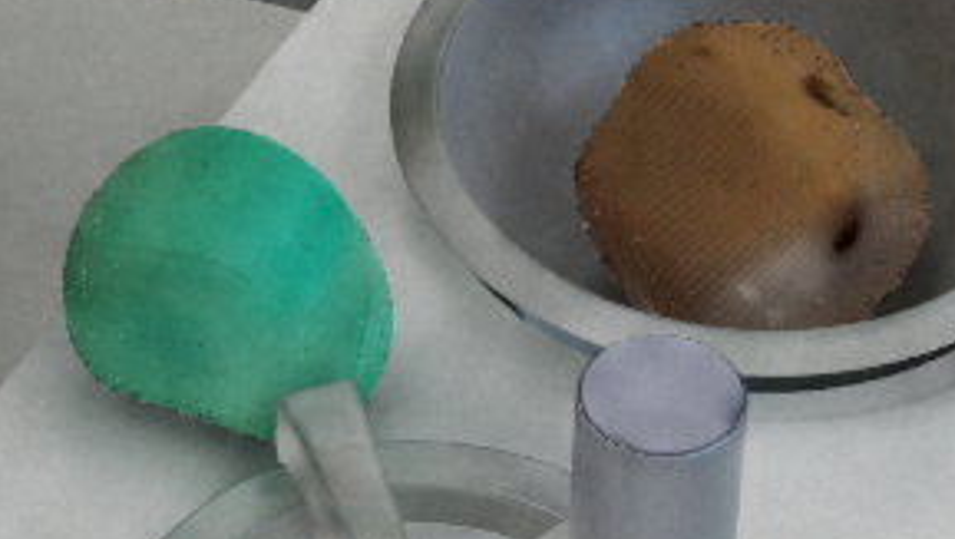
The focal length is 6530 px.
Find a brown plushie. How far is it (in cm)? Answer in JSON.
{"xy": [801, 209], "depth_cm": 146.4}
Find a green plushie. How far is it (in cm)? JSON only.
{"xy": [196, 266], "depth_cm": 139.3}
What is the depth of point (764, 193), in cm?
147.1
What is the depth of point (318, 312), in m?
1.40
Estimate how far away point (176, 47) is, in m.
2.17
